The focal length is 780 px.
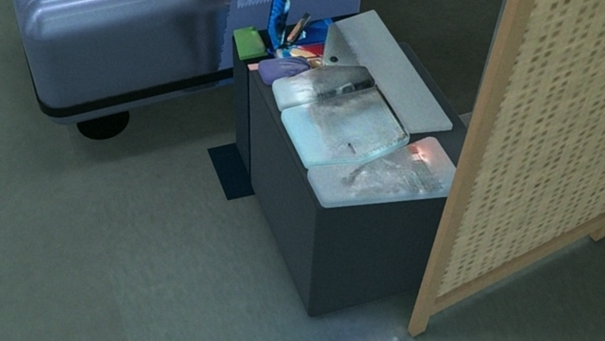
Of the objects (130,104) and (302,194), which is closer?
(302,194)

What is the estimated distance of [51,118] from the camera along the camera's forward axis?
1.617m

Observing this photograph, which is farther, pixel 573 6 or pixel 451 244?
pixel 451 244

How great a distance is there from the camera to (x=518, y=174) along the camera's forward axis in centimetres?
127.0

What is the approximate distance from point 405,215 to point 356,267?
0.147 meters

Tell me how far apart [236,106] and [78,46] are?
35.6 cm

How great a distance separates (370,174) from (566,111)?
31.8 cm

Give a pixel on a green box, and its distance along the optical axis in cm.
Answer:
(248, 40), 153.1 cm

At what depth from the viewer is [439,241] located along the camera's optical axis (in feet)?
4.182

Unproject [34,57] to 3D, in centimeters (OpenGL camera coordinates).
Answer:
(-51.5, 21.7, -149.4)

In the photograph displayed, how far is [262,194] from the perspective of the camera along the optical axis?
63.86 inches

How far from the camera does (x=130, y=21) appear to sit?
1506 mm

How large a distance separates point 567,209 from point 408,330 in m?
0.378

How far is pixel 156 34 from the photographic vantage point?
60.99 inches

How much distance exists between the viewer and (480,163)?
1.152 metres

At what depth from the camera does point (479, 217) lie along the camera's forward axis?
4.280ft

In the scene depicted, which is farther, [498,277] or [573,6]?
[498,277]

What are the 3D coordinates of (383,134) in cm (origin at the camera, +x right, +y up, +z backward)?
(13.8, 6.1, -132.6)
